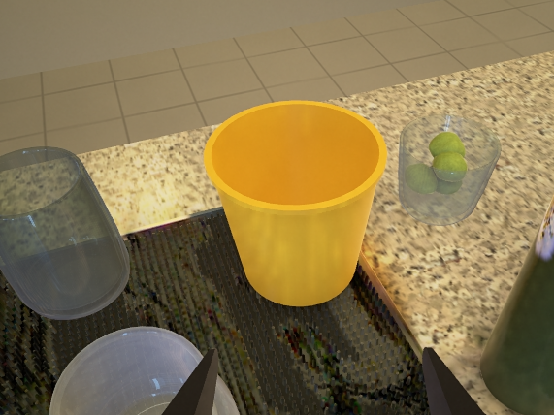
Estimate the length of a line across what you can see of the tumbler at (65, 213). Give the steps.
True size ≈ 12.3 cm
Endpoints: (65, 149), (65, 319)
Apparent size = 319 - 149 = 170 px
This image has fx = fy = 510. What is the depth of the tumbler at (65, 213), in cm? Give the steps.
Distance = focal length * true size / apparent size = 510 * 12.3 / 170 = 36.9 cm
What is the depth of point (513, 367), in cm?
32.2
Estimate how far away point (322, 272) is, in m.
0.362
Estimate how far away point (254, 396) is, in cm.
35.8
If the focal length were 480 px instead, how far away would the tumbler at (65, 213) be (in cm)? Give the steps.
Distance = focal length * true size / apparent size = 480 * 12.3 / 170 = 34.7 cm
